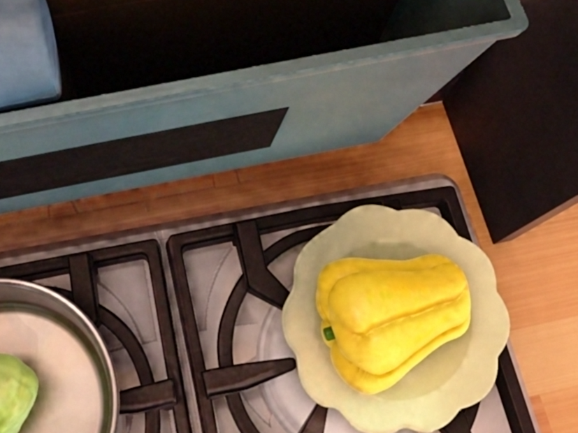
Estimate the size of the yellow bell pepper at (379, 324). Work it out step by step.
Physical size: about 5.7 cm
Opposite edges: (320, 327), (469, 321)
Size in pixels = sqrt((469 - 320)^2 + (327 - 321)^2) = 149 px
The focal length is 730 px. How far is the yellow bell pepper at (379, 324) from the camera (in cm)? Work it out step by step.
Depth = focal length * physical size / size in pixels = 730 * 5.7 / 149 = 27.9 cm
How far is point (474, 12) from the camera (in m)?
0.229
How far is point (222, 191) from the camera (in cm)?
36.2
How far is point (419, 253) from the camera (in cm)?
30.7
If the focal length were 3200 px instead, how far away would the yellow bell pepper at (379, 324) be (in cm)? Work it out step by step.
Depth = focal length * physical size / size in pixels = 3200 * 5.7 / 149 = 122.4 cm
